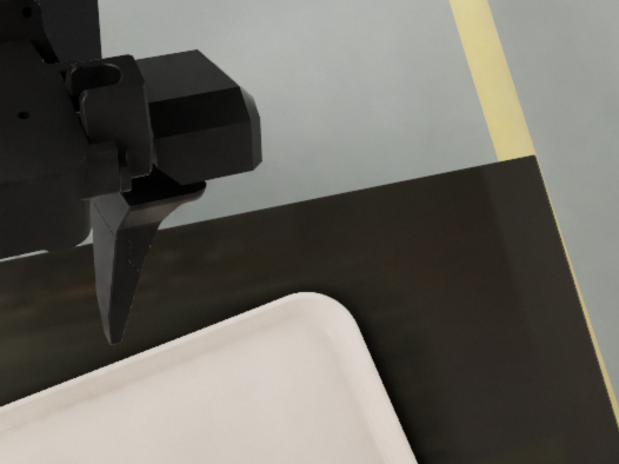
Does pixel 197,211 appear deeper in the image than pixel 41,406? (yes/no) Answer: yes
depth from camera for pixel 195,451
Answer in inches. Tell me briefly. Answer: I'd estimate 23.5 in.
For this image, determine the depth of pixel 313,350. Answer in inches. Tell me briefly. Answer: It's 24.5 in away.
